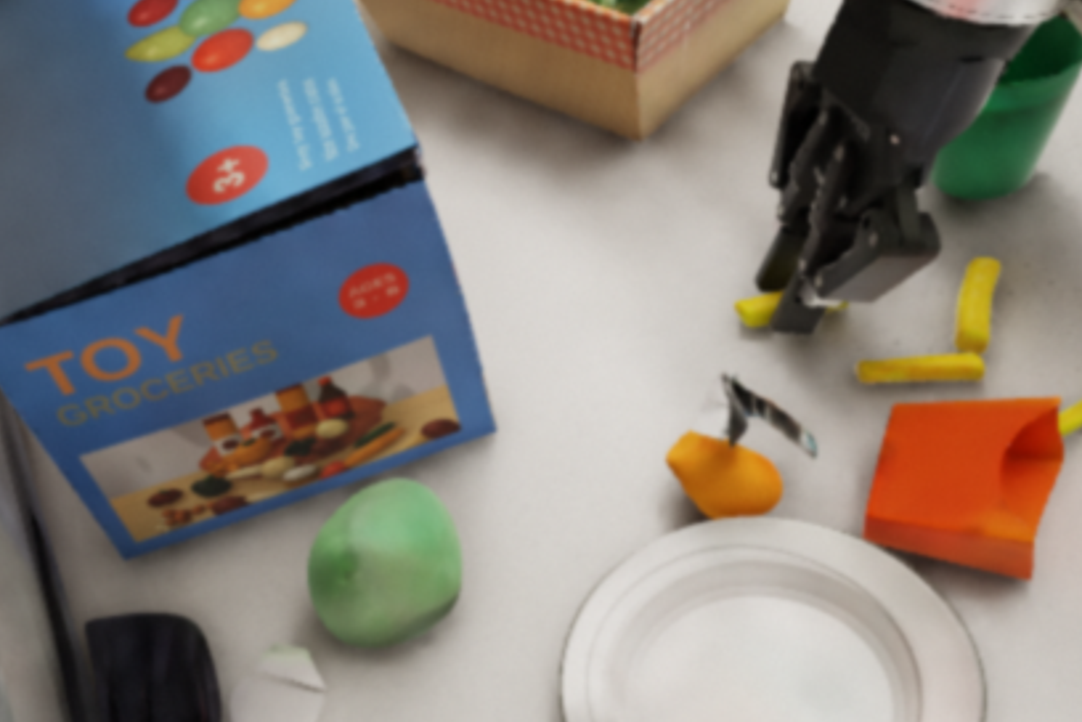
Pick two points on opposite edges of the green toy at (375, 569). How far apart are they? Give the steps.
True size ~ 7.0 cm
Opposite edges: (313, 601), (455, 530)
Size in pixels = sqrt((455 - 313)**2 + (601 - 530)**2) = 159 px
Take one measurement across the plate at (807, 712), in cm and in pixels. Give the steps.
True size ~ 15.9 cm
Opposite edges: (560, 699), (985, 699)
Size in pixels = 985 - 560 = 425 px
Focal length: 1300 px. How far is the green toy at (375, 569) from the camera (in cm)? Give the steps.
Distance from the camera = focal length * true size / size in pixels = 1300 * 7.0 / 159 = 57.2 cm
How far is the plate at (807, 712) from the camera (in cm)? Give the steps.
Distance from the camera = focal length * true size / size in pixels = 1300 * 15.9 / 425 = 48.6 cm
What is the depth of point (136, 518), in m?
0.627
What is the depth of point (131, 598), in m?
0.635
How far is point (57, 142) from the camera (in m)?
0.585
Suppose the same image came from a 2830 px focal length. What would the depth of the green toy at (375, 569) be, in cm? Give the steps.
Distance from the camera = focal length * true size / size in pixels = 2830 * 7.0 / 159 = 124.6 cm
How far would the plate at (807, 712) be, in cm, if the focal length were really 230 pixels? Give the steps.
Distance from the camera = focal length * true size / size in pixels = 230 * 15.9 / 425 = 8.6 cm
